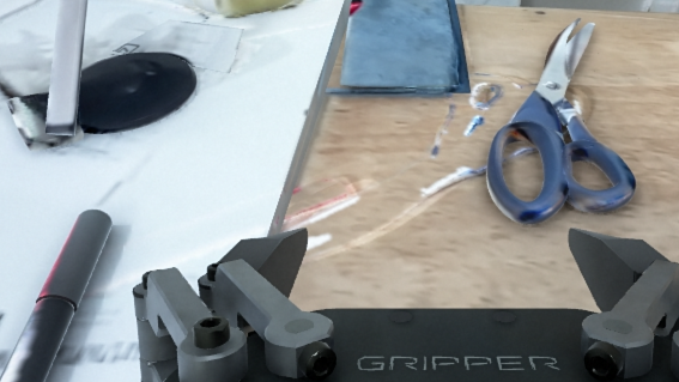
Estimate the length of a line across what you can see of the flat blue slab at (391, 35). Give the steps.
Actual span: about 9.0 cm
Edges: (346, 32), (463, 40)
Apparent span = sqrt((463 - 346)^2 + (40 - 32)^2) = 117 px
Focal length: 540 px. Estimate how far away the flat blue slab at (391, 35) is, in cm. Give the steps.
Distance = focal length * actual span / apparent span = 540 * 9.0 / 117 = 41.5 cm
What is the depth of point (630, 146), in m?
0.331
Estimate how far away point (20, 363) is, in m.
0.199
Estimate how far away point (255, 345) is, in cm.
9.4
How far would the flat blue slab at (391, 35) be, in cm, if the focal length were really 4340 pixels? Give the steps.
Distance = focal length * actual span / apparent span = 4340 * 9.0 / 117 = 333.8 cm
